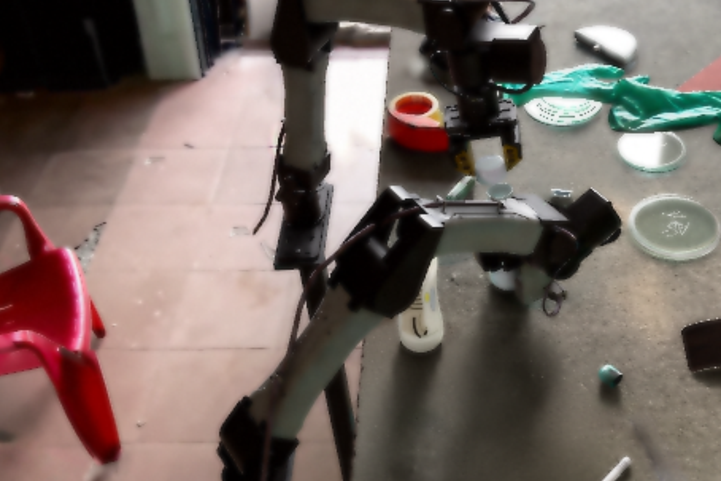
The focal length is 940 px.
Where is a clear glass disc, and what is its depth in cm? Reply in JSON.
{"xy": [648, 145], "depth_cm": 171.5}
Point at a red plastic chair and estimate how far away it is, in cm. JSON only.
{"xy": [32, 318], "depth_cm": 212.5}
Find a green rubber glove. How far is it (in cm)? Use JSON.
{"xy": [677, 107], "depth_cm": 176.2}
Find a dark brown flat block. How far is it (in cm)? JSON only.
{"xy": [710, 337], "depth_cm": 136.9}
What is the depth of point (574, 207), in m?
1.270
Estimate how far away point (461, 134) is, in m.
1.320
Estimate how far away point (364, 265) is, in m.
1.079
